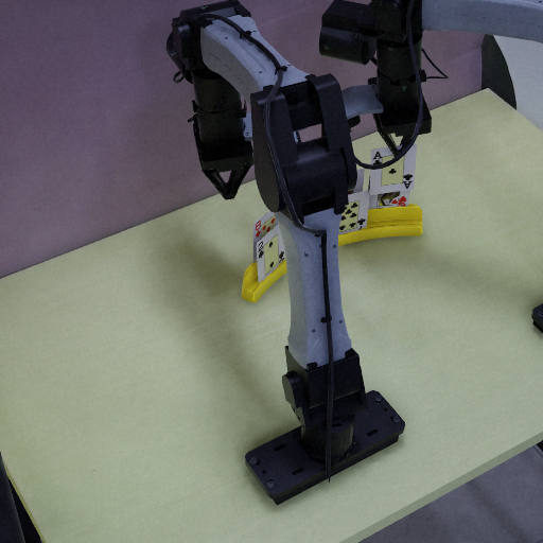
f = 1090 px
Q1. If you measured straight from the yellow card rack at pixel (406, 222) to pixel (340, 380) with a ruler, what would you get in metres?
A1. Just about 0.45 m.

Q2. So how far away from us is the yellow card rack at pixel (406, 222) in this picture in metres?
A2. About 1.63 m.

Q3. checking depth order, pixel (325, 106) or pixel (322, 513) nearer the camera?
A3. Looks like pixel (325, 106).

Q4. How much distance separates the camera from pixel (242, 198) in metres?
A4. The depth is 1.69 m.

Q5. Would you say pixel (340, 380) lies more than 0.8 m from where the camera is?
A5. yes

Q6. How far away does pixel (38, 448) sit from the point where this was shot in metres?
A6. Roughly 1.36 m from the viewpoint.

